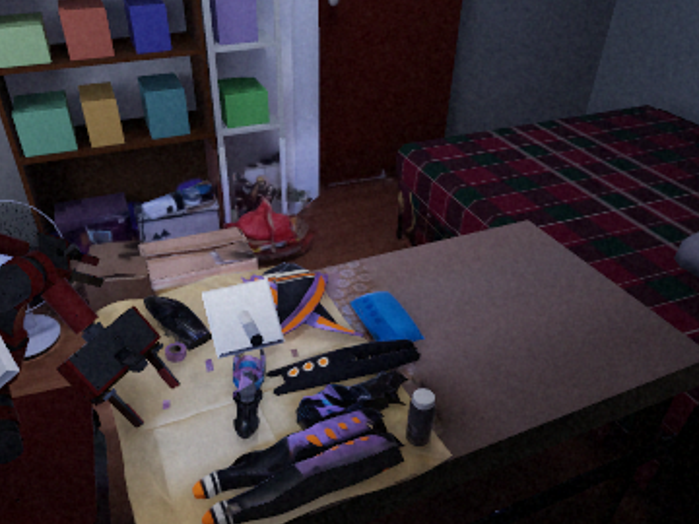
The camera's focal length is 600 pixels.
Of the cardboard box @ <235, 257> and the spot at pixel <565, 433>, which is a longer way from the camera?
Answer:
The cardboard box @ <235, 257>.
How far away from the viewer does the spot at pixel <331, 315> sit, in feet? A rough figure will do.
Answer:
Approximately 5 feet.
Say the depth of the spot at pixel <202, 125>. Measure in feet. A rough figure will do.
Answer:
Approximately 9 feet.
